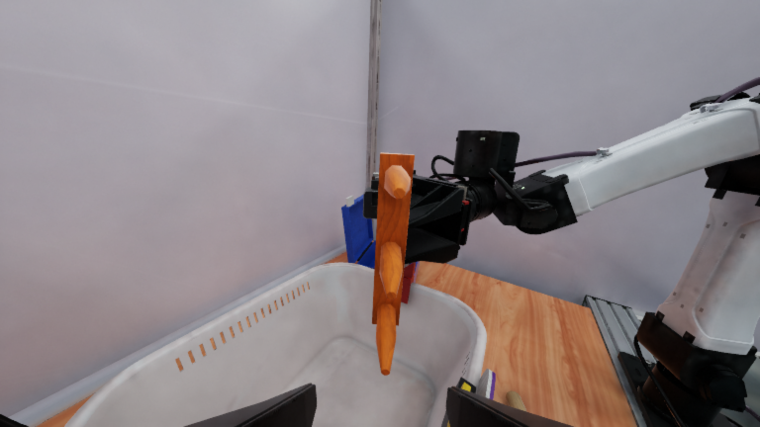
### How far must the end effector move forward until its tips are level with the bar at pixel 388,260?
2.0 in

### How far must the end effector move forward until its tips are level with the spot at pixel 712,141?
6.3 in

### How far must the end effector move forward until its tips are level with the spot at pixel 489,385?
3.2 in

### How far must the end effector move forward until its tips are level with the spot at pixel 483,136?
8.0 in

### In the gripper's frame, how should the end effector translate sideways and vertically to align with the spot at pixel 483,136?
right: 4.9 in, then up: 4.9 in

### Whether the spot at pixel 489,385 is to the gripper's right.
yes

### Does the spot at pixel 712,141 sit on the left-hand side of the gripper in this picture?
no

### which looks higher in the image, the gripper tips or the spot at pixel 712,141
the spot at pixel 712,141

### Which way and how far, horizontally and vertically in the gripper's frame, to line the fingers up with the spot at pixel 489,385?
right: 3.7 in, then down: 3.7 in

